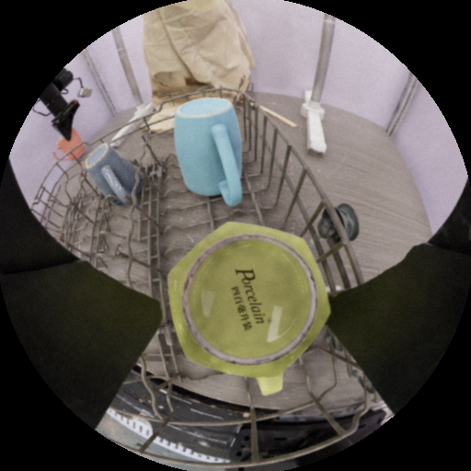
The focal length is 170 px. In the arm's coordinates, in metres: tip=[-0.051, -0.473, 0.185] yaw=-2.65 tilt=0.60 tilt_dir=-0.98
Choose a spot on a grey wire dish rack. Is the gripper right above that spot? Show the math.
Grey wire dish rack: pixel (343, 223)
Going straight down, the gripper lands at: (245, 303)
Gap right in the picture ≈ 0.067 m
Gap up in the picture ≈ 0.044 m
Picture right, in the arm's axes = (cos(yaw), sin(yaw)) = (cos(-2.65), sin(-2.65)) = (-0.882, -0.472)
Picture up, in the arm's axes = (-sin(yaw), cos(yaw)) = (0.472, -0.882)
Move = gap right × picture right + gap up × picture up = 0.067 × (-0.882, -0.472) + 0.044 × (0.472, -0.882) = (-0.038, -0.070) m
Target = tip + move = (-0.051, -0.473) + (-0.038, -0.070) = (-0.089, -0.543) m
Distance to move = √((-0.038)² + (-0.070)²) = 0.080 m
Lined up (within 0.02 m)? 0.080 ≥ 0.02, so no
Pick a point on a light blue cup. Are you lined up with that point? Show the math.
Light blue cup: pixel (208, 133)
Going straight down, the gripper lands at: (245, 303)
Gap right in the picture ≈ -0.028 m
Gap up in the picture ≈ 0.138 m
Picture right, in the arm's axes = (cos(yaw), sin(yaw)) = (cos(-2.65), sin(-2.65)) = (-0.882, -0.472)
Picture up, in the arm's axes = (-sin(yaw), cos(yaw)) = (0.472, -0.882)
Move = gap right × picture right + gap up × picture up = -0.028 × (-0.882, -0.472) + 0.138 × (0.472, -0.882) = (0.090, -0.108) m
Target = tip + move = (-0.051, -0.473) + (0.090, -0.108) = (0.039, -0.581) m
Distance to move = √(0.090² + (-0.108)²) = 0.141 m
Lined up (within 0.02 m)? 0.141 ≥ 0.02, so no
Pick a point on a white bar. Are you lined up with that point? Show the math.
White bar: pixel (318, 149)
Going straight down, the gripper lands at: (245, 303)
Gap right in the picture ≈ 0.129 m
Gap up in the picture ≈ 0.220 m
Picture right, in the arm's axes = (cos(yaw), sin(yaw)) = (cos(-2.65), sin(-2.65)) = (-0.882, -0.472)
Picture up, in the arm's axes = (-sin(yaw), cos(yaw)) = (0.472, -0.882)
Move = gap right × picture right + gap up × picture up = 0.129 × (-0.882, -0.472) + 0.220 × (0.472, -0.882) = (-0.010, -0.255) m
Target = tip + move = (-0.051, -0.473) + (-0.010, -0.255) = (-0.061, -0.728) m
Distance to move = √((-0.010)² + (-0.255)²) = 0.255 m
Lined up (within 0.02 m)? 0.255 ≥ 0.02, so no
